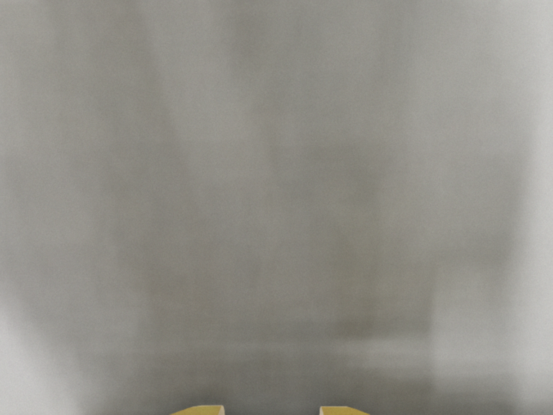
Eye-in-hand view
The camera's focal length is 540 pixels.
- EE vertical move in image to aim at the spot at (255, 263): up
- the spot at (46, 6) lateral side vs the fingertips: left
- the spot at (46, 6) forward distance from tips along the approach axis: 1.9 cm
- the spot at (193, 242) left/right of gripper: left
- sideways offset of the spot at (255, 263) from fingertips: 0.3 cm left
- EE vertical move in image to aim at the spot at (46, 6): up
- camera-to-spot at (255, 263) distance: 10.5 cm
